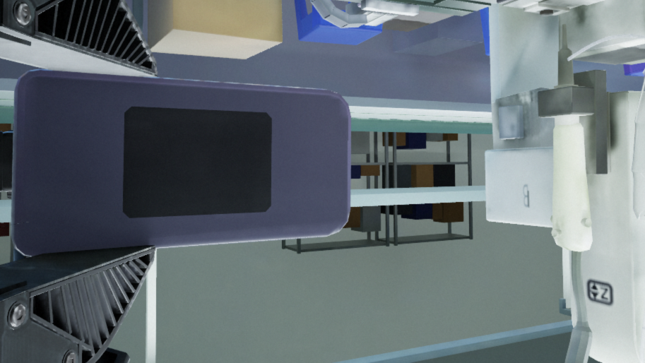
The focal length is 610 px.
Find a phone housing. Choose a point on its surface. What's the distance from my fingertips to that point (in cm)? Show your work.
Where the fingertips would meet: at (124, 160), depth ≈ 19.3 cm
Phone housing: at (82, 126), depth ≈ 17.8 cm
Ahead = object depth − fingertip depth = 17.8 − 19.3 = -1.5 cm
Right of the fingertips ≈ -0.7 cm
Down from the fingertips ≈ -1.1 cm
Distance = √(ahead² + right² + down²) = √((-1.5)² + (-0.7)² + (-1.1)²) = 2.0 cm
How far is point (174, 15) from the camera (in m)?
1.88
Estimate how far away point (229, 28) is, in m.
1.97
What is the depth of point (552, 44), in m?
0.96
